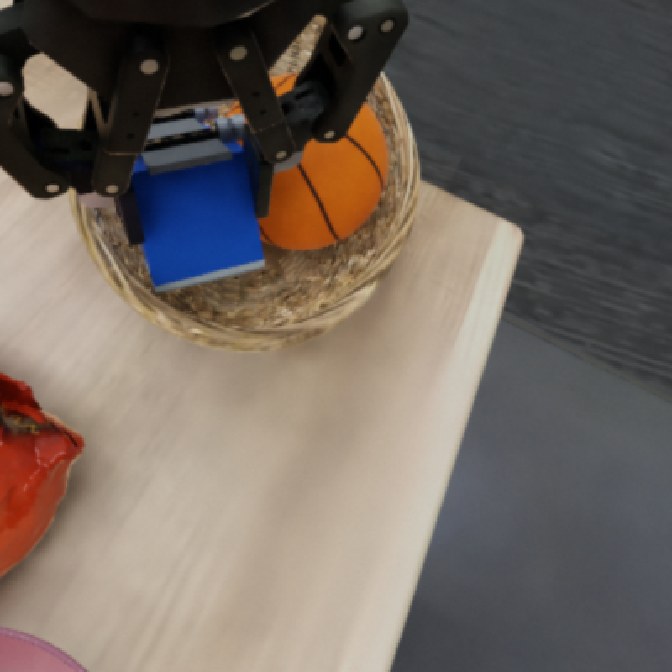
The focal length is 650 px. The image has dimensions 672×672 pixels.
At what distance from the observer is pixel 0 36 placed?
15.9 centimetres

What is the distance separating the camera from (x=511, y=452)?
149.8cm

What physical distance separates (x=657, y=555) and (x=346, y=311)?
4.760 ft

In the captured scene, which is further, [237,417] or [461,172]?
[461,172]

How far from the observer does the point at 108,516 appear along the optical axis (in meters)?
0.273

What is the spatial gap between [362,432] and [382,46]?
0.185m

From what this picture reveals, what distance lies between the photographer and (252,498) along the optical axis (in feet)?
0.961

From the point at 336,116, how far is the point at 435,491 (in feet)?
0.602

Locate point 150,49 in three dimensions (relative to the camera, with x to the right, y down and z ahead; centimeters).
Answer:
(-4.9, -7.6, 16.4)

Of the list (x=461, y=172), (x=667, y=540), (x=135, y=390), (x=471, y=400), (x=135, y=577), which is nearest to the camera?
(x=135, y=577)

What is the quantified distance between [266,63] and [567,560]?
142.2 cm

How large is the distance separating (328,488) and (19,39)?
220mm

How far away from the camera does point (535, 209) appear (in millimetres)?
1916

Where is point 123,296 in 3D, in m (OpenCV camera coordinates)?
(-0.084, -0.016, 0.252)

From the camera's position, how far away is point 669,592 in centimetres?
143.0

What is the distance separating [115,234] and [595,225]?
6.169ft

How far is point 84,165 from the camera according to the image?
0.680 feet

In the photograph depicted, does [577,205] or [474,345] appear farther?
[577,205]

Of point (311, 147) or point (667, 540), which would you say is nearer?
point (311, 147)

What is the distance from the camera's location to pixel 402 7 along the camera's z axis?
18.9cm

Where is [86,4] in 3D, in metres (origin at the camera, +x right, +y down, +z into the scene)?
(-0.055, -0.073, 0.135)

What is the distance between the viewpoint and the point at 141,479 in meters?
0.284

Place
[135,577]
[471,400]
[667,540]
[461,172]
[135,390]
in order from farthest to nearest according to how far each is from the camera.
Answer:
[461,172]
[667,540]
[471,400]
[135,390]
[135,577]
